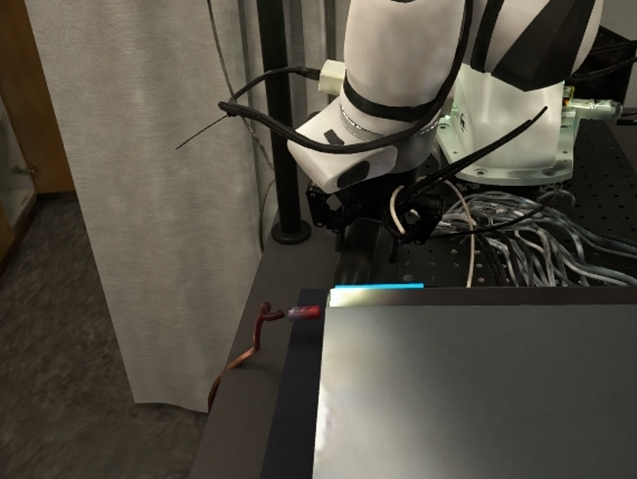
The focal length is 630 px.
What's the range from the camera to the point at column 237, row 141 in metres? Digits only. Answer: 1.3
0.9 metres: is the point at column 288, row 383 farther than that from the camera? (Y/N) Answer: N
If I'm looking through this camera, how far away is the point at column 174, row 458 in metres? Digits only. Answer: 1.7
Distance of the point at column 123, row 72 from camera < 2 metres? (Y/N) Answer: Y
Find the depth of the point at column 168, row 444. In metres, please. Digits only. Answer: 1.7
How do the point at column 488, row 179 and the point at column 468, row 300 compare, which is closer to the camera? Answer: point at column 468, row 300
